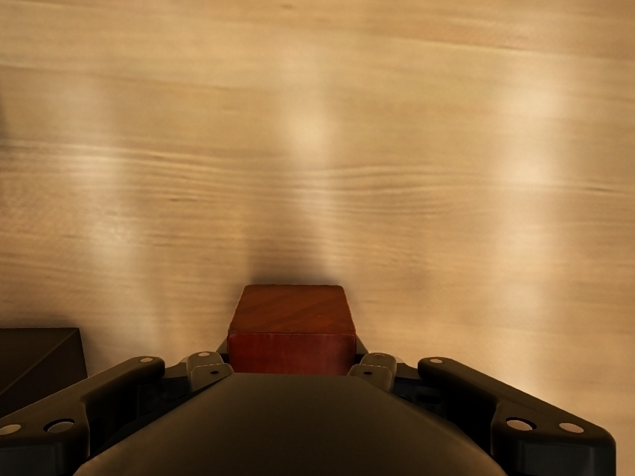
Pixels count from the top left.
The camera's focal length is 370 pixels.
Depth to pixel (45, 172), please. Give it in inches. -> 6.7 inches
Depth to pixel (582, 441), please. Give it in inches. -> 3.2 inches
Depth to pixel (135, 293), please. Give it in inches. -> 7.3 inches
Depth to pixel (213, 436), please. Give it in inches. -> 1.4 inches
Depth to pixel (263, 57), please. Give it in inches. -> 6.4 inches
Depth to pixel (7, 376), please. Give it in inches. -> 5.8 inches
